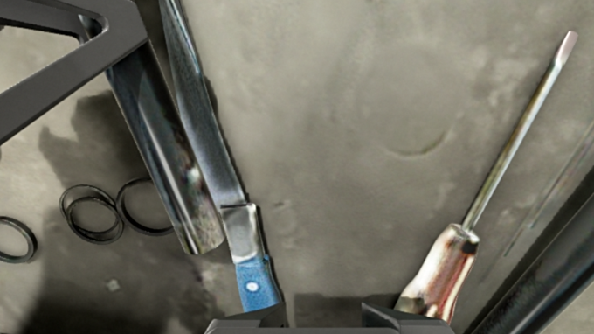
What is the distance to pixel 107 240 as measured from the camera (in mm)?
229

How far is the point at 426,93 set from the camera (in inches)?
7.09

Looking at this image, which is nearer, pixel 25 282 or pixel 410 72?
pixel 410 72

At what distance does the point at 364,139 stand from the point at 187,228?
10.9 centimetres

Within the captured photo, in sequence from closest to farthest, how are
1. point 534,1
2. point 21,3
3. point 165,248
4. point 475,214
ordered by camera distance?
point 21,3 → point 534,1 → point 475,214 → point 165,248

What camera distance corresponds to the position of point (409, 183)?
204 mm

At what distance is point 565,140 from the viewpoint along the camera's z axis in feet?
0.611

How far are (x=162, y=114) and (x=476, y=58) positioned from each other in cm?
16.1

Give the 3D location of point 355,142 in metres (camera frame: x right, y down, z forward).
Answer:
(0.036, -0.015, 0.194)

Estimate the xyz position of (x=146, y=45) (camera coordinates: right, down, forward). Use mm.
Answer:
(-61, -50, 135)

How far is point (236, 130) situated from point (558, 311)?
21.9cm

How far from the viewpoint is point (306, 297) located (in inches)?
9.77

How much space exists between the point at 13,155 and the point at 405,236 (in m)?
0.255

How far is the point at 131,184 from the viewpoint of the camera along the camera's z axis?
0.209 metres

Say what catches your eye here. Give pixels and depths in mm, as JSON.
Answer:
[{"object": "kitchen knife", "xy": [198, 127], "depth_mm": 192}, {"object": "long black tube", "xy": [188, 184], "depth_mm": 149}, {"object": "screwdriver", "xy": [457, 247], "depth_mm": 195}]

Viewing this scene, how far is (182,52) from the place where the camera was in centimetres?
17.6

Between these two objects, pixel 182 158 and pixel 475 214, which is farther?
pixel 475 214

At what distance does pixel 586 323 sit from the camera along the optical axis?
9.66 inches
